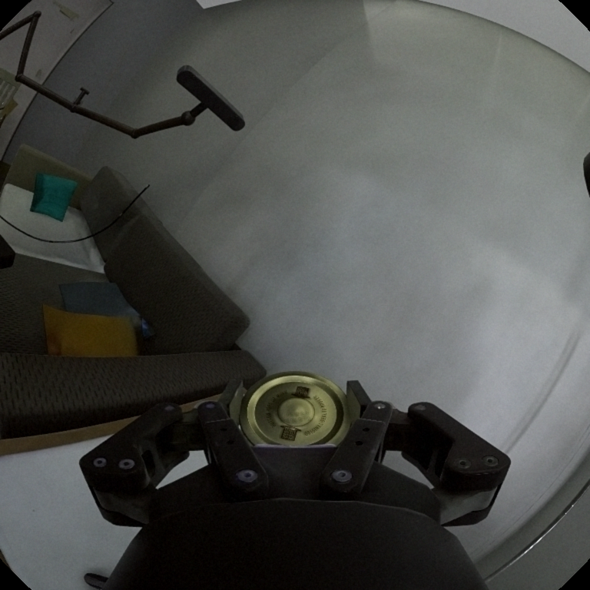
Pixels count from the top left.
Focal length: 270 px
From this vantage point, how far off is the teal cushion at (55, 207)? Tell me briefly.
Answer: Somewhere near 92.0 centimeters.
Which is further into the scene, the spot at (127, 386) or the spot at (28, 291)? Tell me briefly.
Answer: I think the spot at (28, 291).
Estimate how far from the lens the spot at (150, 298) is. Tell me briefly.
Answer: Approximately 79.5 centimeters.
So how far away from us is the spot at (229, 310) in this picture? Tell me briefly.
Answer: Approximately 75.0 centimeters.
How far from the camera would you say the spot at (15, 377) is? Tell me briefly.
Answer: The camera is 22.3 centimeters from the spot at (15, 377).
Find the real distance, not the image one, between the teal cushion at (55, 207) and the spot at (15, 377). Tell me briefly.
Answer: Somewhere around 118.0 centimeters.
Say how far the spot at (150, 298) is from the spot at (522, 112). Tell me briefly.
Answer: 152.2 centimeters or so.
Find the distance between the spot at (402, 264) and the camera. Tell me briefly.
Answer: Close to 74.4 centimeters.
